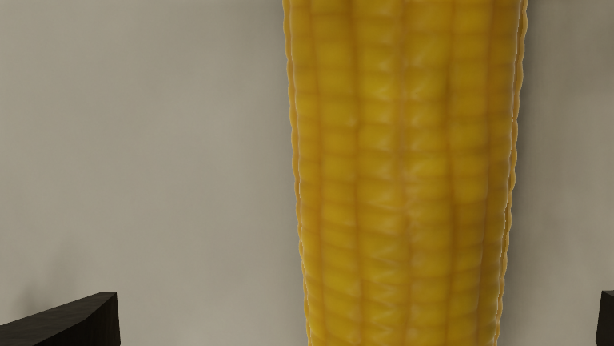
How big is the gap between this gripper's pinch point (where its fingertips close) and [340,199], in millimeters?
34

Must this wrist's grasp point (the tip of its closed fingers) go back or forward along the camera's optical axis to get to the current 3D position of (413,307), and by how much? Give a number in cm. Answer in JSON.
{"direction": "forward", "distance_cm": 3.1}

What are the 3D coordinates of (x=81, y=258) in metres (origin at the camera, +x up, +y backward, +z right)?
(-0.035, -0.243, -0.093)

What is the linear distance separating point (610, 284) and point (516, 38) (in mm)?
67

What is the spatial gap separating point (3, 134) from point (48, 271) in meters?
0.062

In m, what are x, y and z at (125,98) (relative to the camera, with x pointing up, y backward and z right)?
(0.027, -0.213, -0.065)

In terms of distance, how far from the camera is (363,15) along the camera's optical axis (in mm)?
106

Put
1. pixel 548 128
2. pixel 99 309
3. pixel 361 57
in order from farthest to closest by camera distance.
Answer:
pixel 548 128
pixel 361 57
pixel 99 309

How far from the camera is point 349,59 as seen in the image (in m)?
0.110

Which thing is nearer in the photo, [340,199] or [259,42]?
[340,199]

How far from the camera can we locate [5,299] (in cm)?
27.8

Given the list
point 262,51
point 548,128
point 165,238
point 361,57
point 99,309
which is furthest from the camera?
point 165,238

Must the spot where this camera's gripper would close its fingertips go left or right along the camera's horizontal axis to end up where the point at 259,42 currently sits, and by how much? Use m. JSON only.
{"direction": "left", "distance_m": 0.022}

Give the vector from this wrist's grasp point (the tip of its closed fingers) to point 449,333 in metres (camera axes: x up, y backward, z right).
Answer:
(-0.011, -0.033, 0.022)

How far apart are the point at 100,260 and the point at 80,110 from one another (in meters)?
0.060

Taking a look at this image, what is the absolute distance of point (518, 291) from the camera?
6.02 inches

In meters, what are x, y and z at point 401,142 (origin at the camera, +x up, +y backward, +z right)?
(0.006, -0.111, 0.018)

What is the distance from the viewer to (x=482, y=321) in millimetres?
126

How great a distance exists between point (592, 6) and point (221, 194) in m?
0.122

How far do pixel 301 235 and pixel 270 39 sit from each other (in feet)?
0.232

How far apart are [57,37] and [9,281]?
0.120 metres

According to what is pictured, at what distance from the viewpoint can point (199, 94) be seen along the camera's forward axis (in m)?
0.195

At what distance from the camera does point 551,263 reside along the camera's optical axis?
147mm

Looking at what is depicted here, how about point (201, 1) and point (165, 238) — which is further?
point (165, 238)

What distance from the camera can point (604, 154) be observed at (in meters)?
0.137

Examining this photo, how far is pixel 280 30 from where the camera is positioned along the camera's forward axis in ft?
0.574

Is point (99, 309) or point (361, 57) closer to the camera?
point (99, 309)
